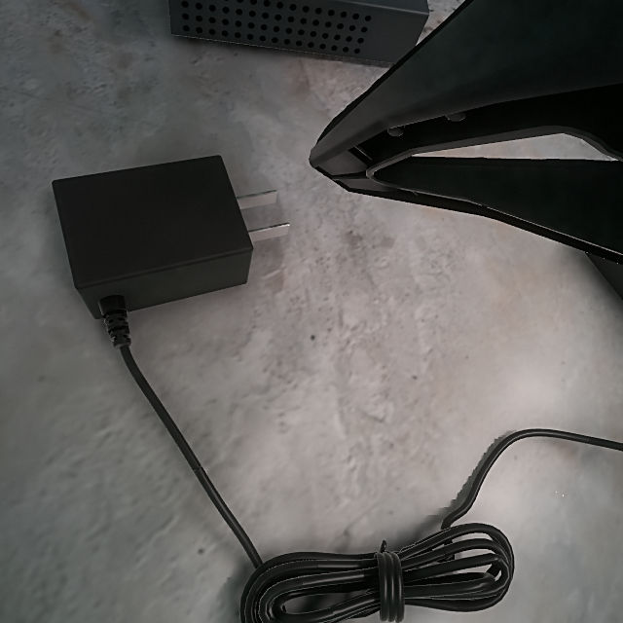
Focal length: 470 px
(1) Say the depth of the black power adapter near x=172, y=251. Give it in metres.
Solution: 0.131
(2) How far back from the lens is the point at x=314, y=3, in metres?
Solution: 0.180
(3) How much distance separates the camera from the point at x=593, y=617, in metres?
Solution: 0.143
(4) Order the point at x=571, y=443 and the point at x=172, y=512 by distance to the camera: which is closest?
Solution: point at x=172, y=512
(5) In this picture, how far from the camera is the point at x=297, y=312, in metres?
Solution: 0.159
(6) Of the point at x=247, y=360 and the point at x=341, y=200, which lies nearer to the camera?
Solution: point at x=247, y=360
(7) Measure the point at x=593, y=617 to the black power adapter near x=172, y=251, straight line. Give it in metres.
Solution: 0.165
